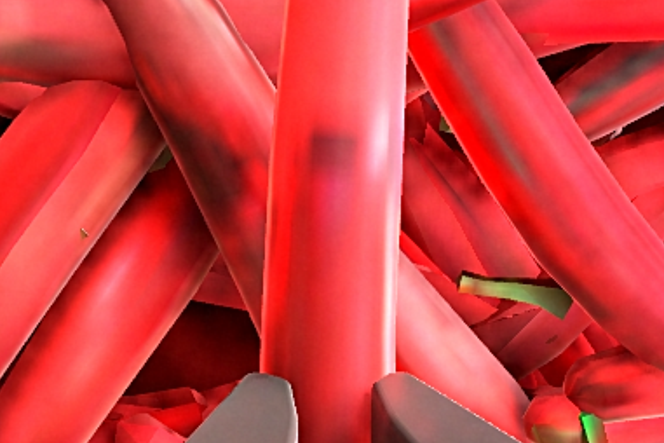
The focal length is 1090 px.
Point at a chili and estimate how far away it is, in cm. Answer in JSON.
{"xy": [574, 231], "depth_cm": 15.7}
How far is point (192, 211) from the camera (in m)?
0.158
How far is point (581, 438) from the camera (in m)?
0.173
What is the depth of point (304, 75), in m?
0.097
